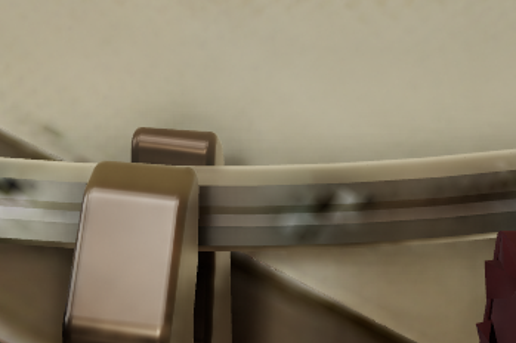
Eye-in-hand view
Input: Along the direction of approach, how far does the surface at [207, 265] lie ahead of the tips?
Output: Approx. 2.7cm
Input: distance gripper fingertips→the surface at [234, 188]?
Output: Approx. 1.9cm
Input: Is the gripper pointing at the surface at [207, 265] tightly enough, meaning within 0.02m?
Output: Yes
